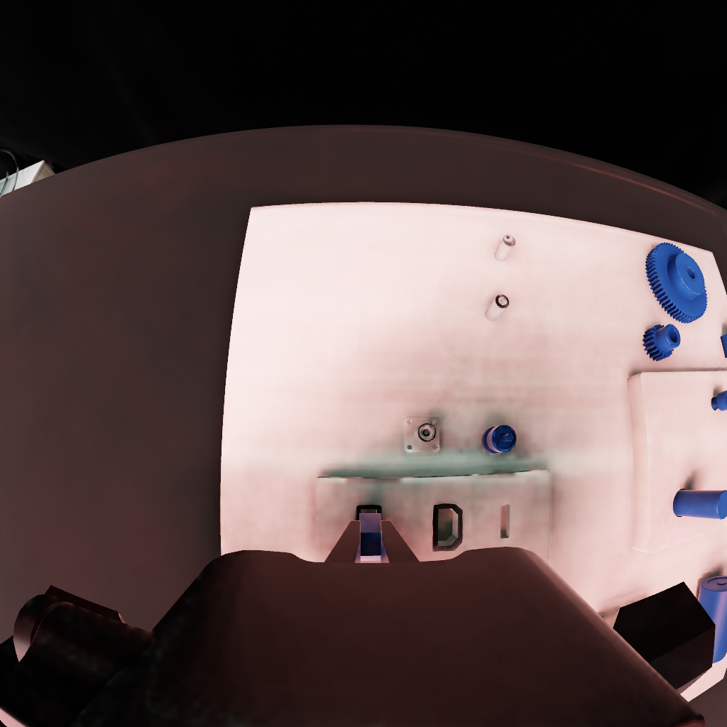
Compute the depth of the blue cylinder at (684, 499) in camera coordinates.
[A] 31 cm [B] 14 cm
-> B
Estimate depth: the surface at (299, 162).
[A] 44 cm [B] 23 cm [C] 84 cm [D] 12 cm
-> B
which one closer to camera, the surface at (172, 179) or the surface at (407, 458)?
[A] the surface at (407, 458) [B] the surface at (172, 179)
-> A
Need to know the nearer one: the surface at (478, 141) or the surface at (117, 454).
[A] the surface at (117, 454) [B] the surface at (478, 141)
-> A
How far away from the viewer does the surface at (409, 586) sit?
[A] 3 cm [B] 2 cm
-> A
So is the surface at (512, 532) further from the camera than 7.5 cm, would you say?
[A] No [B] Yes
-> B
